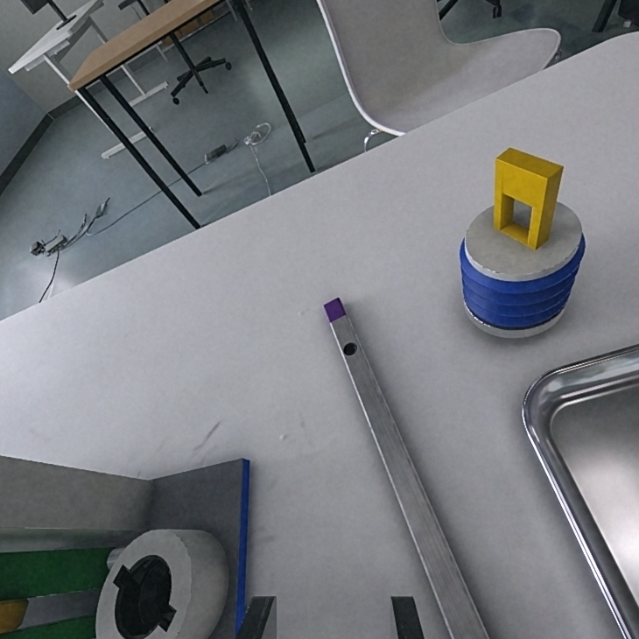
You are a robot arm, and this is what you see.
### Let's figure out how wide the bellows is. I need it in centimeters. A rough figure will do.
5 cm

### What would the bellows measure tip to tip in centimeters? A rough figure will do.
Maybe 9 cm.

